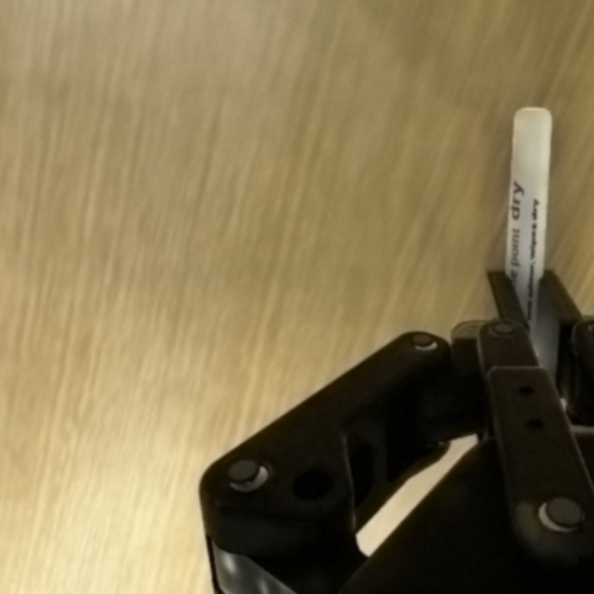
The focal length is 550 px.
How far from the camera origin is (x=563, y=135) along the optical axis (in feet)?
0.53

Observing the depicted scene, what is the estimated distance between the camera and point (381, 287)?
197 millimetres

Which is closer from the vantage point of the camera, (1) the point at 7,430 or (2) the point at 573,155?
(2) the point at 573,155

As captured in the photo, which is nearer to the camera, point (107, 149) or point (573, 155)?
point (573, 155)

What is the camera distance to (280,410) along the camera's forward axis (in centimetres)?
22.9

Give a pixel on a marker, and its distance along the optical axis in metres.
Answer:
(527, 190), 0.137 metres

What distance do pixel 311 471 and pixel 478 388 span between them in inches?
1.82

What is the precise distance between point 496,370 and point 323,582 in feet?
0.14

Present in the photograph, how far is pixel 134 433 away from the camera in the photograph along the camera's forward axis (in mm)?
244

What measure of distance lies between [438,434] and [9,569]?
23.4cm

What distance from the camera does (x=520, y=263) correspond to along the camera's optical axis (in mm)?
146

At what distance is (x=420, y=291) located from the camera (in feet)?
0.64

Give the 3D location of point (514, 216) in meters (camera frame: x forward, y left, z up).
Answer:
(0.143, -0.062, 0.023)

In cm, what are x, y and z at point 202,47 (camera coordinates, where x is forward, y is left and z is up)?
(16.9, 2.6, 7.7)

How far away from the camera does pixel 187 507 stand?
0.26m

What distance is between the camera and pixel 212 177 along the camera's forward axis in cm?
18.9

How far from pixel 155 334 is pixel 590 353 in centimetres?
15.7
